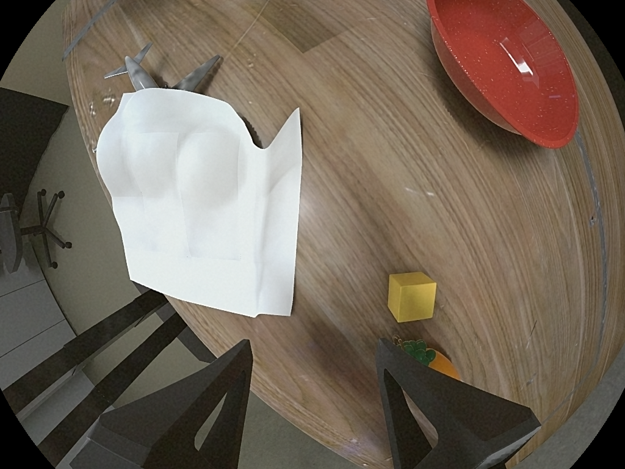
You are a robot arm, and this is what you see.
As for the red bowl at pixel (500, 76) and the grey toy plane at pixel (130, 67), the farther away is the red bowl.
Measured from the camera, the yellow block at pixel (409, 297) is 0.144 meters away.
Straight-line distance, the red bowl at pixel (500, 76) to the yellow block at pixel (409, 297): 0.214 meters.
